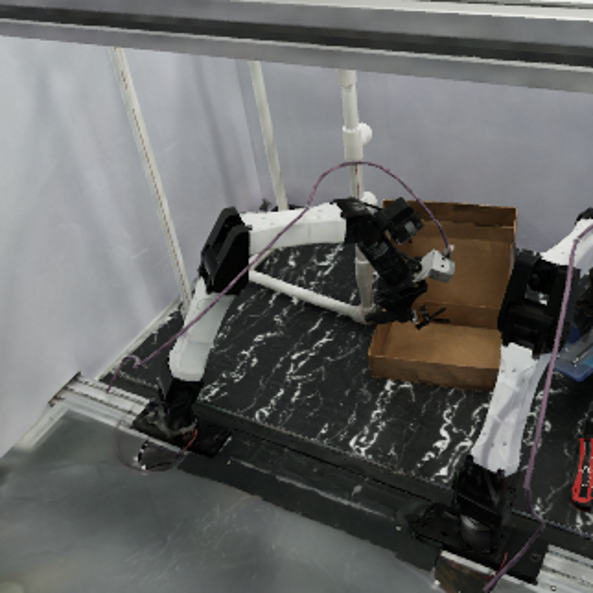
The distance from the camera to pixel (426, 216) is 1.6 m.
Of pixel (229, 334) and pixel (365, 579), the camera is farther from pixel (229, 334).
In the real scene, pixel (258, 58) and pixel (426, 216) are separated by 1.1 m, point to point.
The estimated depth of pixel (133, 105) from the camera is 1.5 m.
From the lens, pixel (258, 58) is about 0.5 m away.
